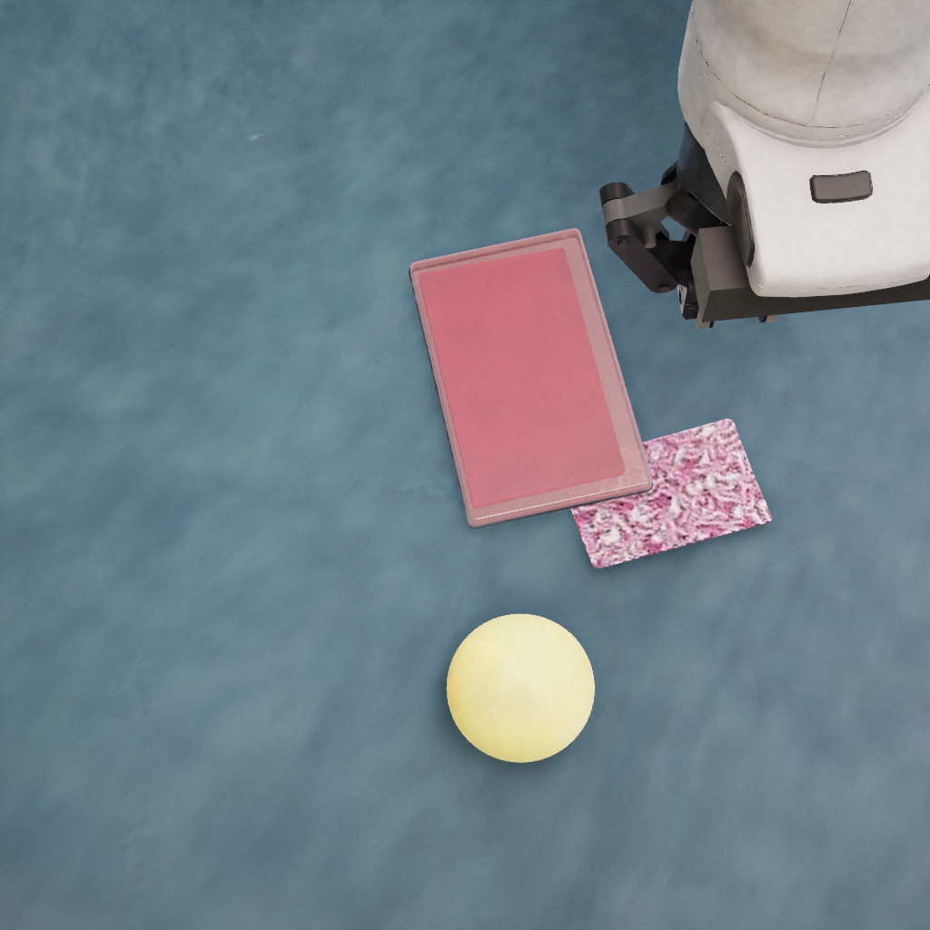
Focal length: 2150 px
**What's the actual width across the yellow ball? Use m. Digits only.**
0.061

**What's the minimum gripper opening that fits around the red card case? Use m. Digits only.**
0.084

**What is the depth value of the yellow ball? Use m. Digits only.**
0.882

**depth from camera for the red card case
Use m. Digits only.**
1.003

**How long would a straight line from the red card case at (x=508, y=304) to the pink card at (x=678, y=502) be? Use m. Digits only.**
0.123

